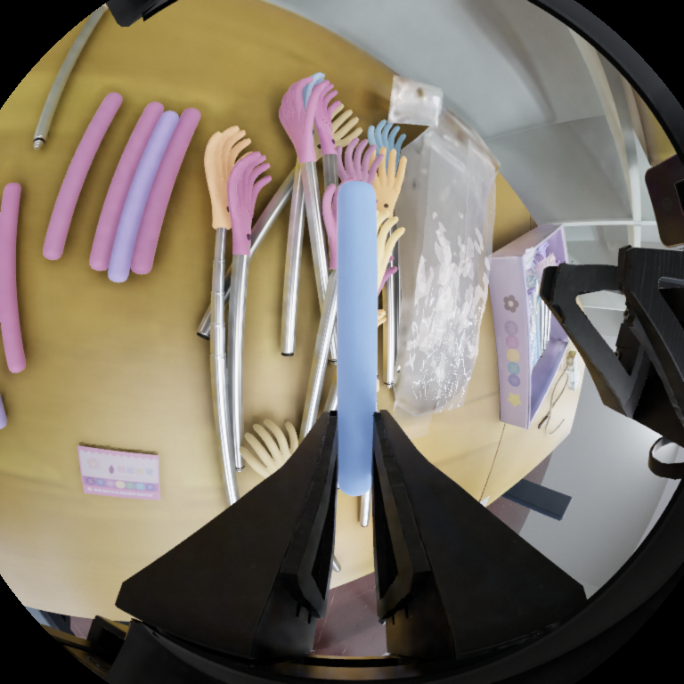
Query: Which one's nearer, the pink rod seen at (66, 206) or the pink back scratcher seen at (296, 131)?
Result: pink rod
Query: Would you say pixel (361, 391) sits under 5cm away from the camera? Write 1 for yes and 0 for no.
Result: 0
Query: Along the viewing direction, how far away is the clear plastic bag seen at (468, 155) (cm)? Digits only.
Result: 22.4
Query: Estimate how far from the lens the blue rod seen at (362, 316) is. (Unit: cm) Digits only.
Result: 8.4
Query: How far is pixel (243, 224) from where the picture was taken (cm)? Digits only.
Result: 14.1
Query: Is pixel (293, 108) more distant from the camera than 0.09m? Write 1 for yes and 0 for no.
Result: 1
